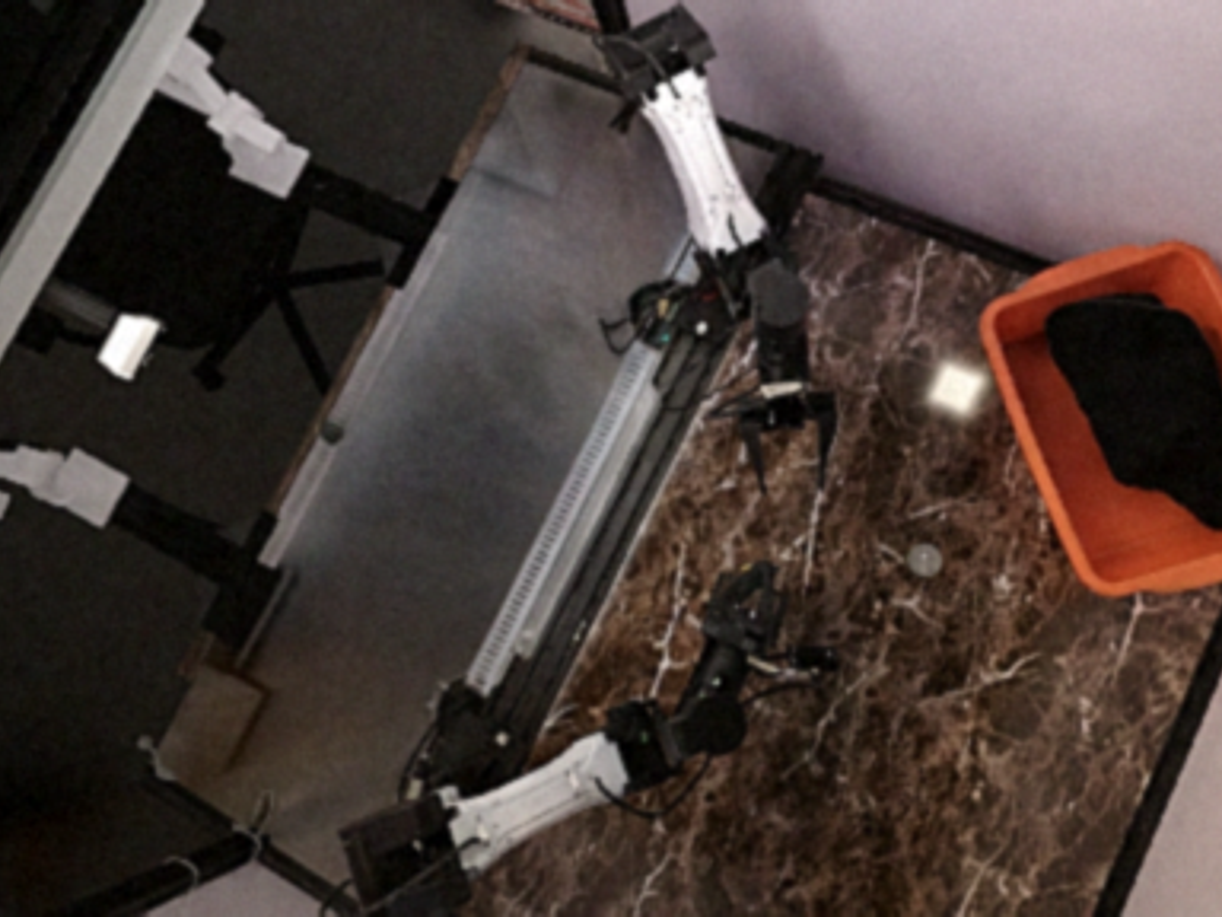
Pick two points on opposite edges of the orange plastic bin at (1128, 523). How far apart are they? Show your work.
Physical size ~ 40.7 cm
Opposite edges: (1081, 258), (1219, 581)
Size in the image = sqrt((1219 - 1081)**2 + (581 - 258)**2) = 351 px
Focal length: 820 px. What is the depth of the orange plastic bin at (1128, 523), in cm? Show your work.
Depth = focal length * physical size / size in the image = 820 * 40.7 / 351 = 95.1 cm
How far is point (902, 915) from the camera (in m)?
1.006
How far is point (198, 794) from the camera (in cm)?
116.3
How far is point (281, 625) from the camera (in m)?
1.186
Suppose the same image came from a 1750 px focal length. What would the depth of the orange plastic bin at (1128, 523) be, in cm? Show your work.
Depth = focal length * physical size / size in the image = 1750 * 40.7 / 351 = 202.9 cm
